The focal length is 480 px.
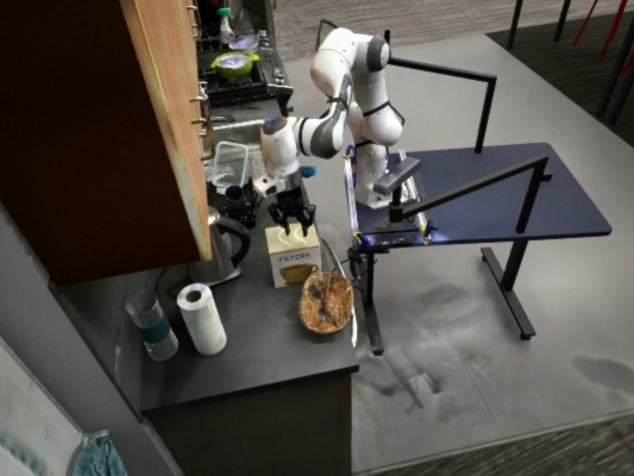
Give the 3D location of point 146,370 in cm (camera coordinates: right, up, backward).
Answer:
(-48.5, -37.8, -134.2)

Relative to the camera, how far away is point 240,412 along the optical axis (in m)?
1.398

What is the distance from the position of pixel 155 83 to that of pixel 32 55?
158mm

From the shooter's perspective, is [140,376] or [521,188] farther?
[521,188]

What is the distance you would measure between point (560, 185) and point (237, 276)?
4.483 ft

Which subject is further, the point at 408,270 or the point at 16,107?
the point at 408,270

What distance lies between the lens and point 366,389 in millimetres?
2204

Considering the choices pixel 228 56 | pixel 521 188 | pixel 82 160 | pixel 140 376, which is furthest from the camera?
pixel 228 56

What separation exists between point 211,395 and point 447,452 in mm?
1176

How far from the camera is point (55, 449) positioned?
1077mm

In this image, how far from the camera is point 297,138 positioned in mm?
1240

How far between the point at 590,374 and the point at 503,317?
0.443m

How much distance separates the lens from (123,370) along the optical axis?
1.185 metres

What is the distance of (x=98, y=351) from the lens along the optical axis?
3.430 ft

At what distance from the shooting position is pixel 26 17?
0.592m

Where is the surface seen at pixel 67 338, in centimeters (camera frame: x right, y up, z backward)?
(-52.7, -21.2, -98.8)

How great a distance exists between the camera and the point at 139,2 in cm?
64.3
